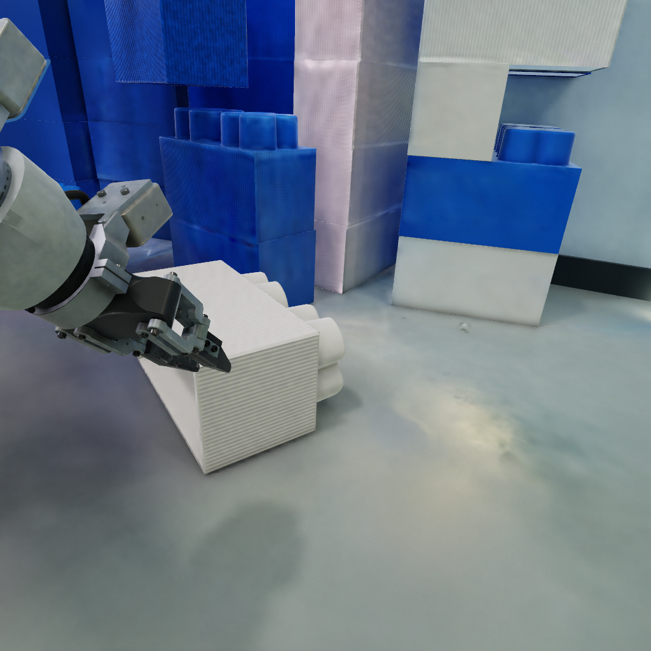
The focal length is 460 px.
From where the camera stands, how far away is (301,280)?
36.73 inches

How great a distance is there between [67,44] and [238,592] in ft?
4.50

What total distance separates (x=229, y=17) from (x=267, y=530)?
78.9 cm

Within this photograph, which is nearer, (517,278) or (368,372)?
(368,372)

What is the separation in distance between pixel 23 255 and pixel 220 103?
0.99 metres

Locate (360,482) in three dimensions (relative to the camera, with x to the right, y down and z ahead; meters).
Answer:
(0.041, 0.182, 0.532)

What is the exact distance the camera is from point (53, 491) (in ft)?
1.65

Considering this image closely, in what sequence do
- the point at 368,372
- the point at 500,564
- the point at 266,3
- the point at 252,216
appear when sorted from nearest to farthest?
1. the point at 500,564
2. the point at 368,372
3. the point at 252,216
4. the point at 266,3

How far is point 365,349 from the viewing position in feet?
2.67

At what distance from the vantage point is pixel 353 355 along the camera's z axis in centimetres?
79.1

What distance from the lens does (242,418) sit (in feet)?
1.73

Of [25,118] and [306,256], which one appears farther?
[25,118]

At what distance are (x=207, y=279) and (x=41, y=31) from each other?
3.129 feet

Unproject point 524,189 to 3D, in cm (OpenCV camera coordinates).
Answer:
(35.6, -24.3, 82.1)

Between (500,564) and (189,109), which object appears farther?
(189,109)

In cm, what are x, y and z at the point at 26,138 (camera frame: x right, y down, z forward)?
(-84.2, -52.7, 129.4)

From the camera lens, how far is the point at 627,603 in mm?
416

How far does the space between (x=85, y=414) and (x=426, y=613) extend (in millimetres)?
484

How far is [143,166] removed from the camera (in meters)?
1.25

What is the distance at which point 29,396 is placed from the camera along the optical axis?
0.65 m

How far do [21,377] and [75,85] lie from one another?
923mm

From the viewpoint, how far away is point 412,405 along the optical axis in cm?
67.1

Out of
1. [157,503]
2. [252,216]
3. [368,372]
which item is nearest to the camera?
[157,503]
